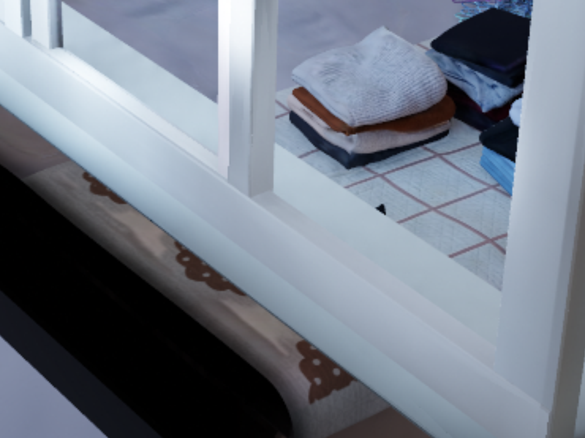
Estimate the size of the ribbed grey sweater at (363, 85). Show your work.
Physical size ≈ 27.9 cm
Opposite edges: (321, 104), (429, 56)
Size in pixels = √((429 - 321)² + (104 - 56)²) = 118 px
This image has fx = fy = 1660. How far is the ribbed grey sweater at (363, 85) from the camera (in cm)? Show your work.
Distance from the camera = focal length × physical size / size in pixels = 1660 × 27.9 / 118 = 392.5 cm
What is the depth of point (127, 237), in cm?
340.3
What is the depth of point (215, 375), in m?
3.237
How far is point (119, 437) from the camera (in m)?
3.606
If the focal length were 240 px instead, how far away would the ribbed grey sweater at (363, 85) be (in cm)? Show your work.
Distance from the camera = focal length × physical size / size in pixels = 240 × 27.9 / 118 = 56.7 cm
